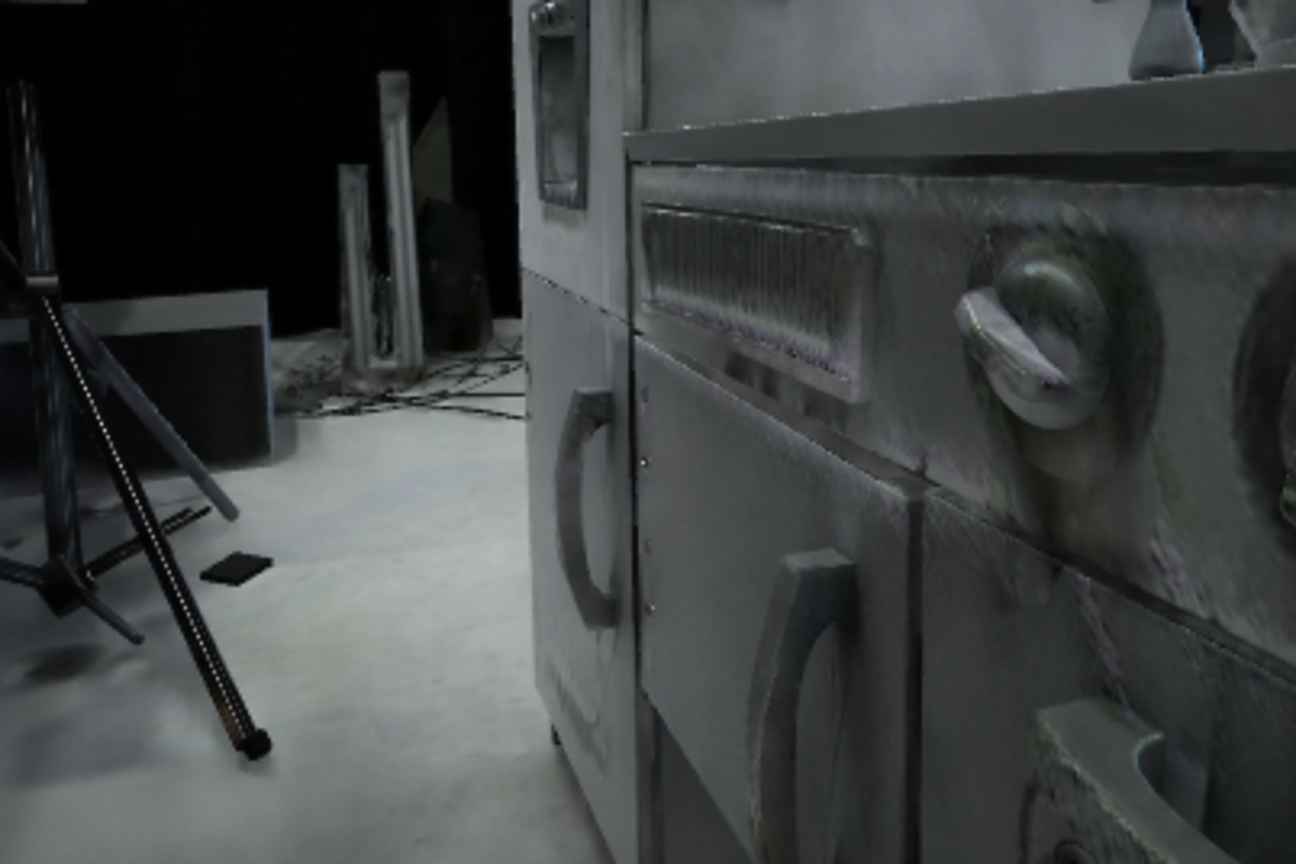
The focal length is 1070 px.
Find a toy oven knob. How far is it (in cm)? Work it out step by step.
Position in the image: (1036, 327)
Edge pixels: (1002, 274), (1092, 409)
Size in the image = sqrt((1092 - 1002)**2 + (409 - 274)**2) = 162 px
True size ~ 3.3 cm
Distance = focal length * true size / size in the image = 1070 * 3.3 / 162 = 21.8 cm
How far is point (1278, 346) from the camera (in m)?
0.17
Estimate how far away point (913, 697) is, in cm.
27.4
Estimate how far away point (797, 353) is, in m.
0.32
